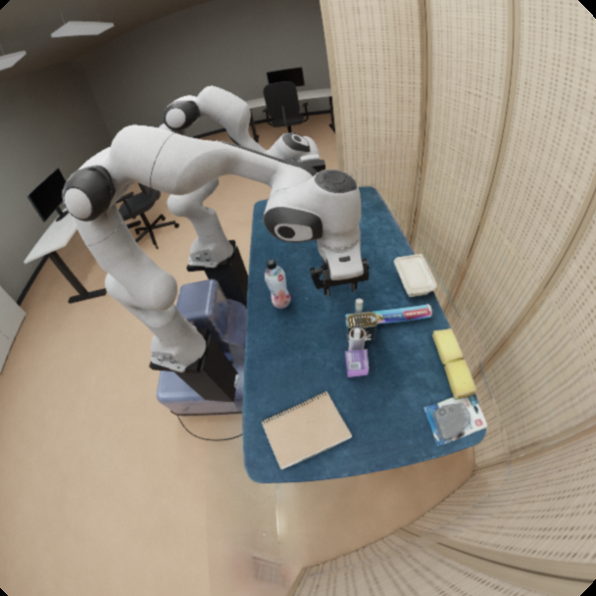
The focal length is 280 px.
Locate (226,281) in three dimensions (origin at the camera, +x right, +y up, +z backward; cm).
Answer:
(-33.4, 7.6, -130.7)

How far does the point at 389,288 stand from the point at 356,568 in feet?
3.515

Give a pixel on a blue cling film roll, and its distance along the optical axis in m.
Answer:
[400, 315], 0.894 m

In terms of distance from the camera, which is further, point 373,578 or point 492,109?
point 492,109

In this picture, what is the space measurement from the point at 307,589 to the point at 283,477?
20.58 inches

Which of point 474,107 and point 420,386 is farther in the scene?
point 474,107

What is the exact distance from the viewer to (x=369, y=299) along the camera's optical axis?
3.284 feet

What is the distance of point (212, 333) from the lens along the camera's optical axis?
3.692 feet

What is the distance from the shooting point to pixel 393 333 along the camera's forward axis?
896 mm

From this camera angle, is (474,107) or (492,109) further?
(474,107)

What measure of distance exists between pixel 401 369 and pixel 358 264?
449 millimetres

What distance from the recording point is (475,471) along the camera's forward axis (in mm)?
1059

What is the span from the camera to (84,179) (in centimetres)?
36.0

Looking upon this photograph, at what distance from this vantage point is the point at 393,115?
1.164 m

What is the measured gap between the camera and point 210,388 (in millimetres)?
1048

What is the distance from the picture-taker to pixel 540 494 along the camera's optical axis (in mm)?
398

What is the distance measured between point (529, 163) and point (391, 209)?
0.965 m

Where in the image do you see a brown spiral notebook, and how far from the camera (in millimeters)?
[303,429], 728 millimeters

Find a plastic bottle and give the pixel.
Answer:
(279, 300)

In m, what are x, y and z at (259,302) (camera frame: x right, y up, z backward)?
(-0.146, -0.017, -1.062)
